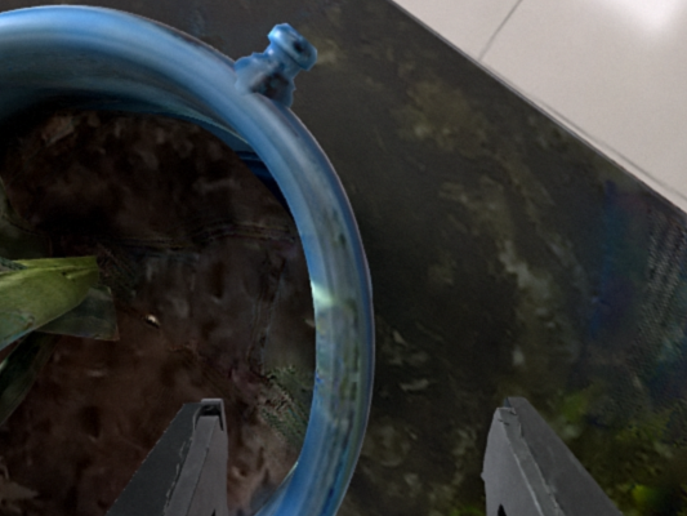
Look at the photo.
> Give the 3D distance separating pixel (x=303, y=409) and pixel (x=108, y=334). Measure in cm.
4.7
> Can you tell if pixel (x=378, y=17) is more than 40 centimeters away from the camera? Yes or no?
No.
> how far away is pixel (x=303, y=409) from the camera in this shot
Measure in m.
0.178
